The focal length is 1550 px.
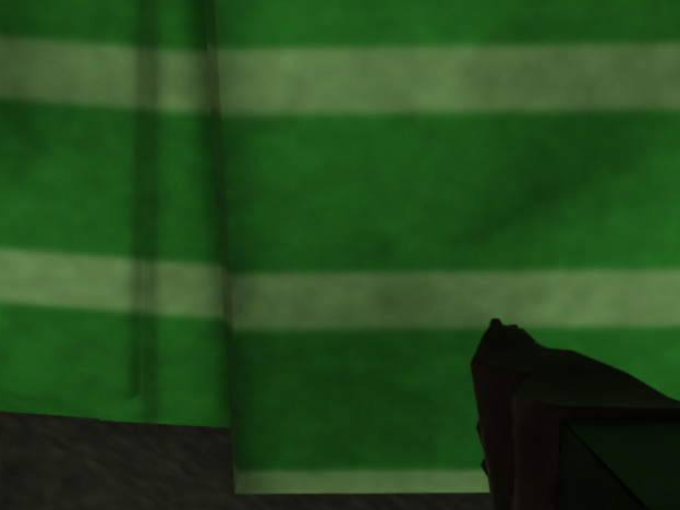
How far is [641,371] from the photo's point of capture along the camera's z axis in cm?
17.2

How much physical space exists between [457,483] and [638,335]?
0.094 ft

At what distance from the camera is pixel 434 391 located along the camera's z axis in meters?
0.17

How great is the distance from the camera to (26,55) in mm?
163

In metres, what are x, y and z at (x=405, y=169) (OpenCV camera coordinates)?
(0.007, -0.009, 0.160)

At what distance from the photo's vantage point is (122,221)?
17.3 cm

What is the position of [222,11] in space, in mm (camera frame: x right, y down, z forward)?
(-11, -24, 152)

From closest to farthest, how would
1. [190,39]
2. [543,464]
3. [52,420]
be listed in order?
[543,464]
[190,39]
[52,420]

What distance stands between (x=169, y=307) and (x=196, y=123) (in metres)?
0.02

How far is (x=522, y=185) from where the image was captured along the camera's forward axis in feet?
0.53

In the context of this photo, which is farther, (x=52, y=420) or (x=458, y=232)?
(x=52, y=420)

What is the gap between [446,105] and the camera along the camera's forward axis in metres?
0.16

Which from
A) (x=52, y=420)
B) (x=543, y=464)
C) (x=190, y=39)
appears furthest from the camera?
(x=52, y=420)

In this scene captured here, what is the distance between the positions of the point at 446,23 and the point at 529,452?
50mm

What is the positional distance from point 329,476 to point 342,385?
1.4 cm

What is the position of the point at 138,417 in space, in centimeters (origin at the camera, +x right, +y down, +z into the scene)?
(-2.4, 2.0, 18.9)

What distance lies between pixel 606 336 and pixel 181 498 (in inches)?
2.56

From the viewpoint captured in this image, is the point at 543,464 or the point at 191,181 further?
the point at 191,181

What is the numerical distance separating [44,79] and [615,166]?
6.1 cm

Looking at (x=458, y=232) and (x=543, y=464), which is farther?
(x=458, y=232)

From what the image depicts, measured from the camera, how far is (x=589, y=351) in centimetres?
17.1

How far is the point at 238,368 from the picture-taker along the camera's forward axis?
17.3 cm

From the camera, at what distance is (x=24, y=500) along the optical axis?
205 millimetres
